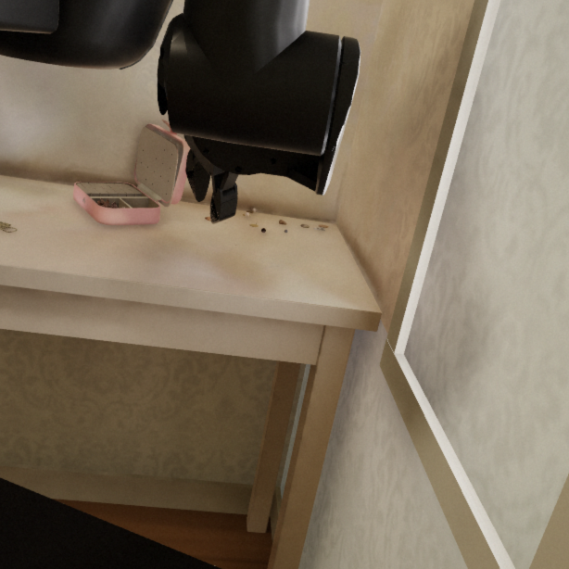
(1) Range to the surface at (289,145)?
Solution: 413 mm
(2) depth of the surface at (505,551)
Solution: 493 mm
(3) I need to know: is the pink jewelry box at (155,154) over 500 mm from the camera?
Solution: Yes
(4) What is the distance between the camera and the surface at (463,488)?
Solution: 557 mm
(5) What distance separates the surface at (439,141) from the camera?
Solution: 720 mm
